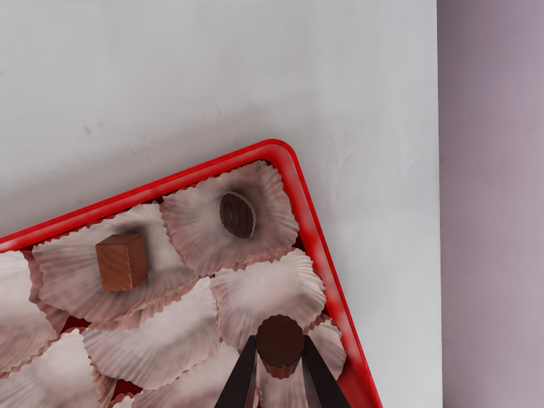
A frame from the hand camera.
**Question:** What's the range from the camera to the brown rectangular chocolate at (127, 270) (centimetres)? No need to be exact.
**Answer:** 11

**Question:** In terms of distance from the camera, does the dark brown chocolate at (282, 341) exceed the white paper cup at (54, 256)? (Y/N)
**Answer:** N.

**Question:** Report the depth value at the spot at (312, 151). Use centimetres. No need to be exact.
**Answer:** 14

